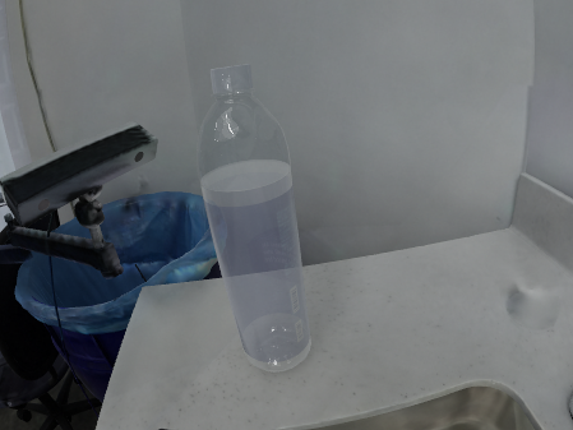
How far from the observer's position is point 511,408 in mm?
263

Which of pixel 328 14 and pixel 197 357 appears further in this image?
pixel 328 14

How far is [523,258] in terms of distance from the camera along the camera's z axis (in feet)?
1.399

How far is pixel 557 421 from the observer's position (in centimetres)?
20.1

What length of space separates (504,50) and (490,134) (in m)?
0.143

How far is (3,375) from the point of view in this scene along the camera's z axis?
0.735 meters

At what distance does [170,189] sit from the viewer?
105.2 cm

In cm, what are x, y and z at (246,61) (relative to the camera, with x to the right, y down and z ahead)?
(-9.8, -36.1, 75.4)

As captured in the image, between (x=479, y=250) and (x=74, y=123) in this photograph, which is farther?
(x=74, y=123)

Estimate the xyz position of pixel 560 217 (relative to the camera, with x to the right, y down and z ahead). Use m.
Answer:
(0.393, 0.005, 0.381)

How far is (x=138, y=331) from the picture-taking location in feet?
1.307

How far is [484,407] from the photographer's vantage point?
0.978 ft

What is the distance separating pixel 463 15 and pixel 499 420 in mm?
569

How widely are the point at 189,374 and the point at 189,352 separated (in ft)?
0.108

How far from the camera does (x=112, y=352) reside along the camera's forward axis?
0.564m

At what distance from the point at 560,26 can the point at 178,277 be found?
0.728 metres

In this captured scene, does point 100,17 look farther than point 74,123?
No
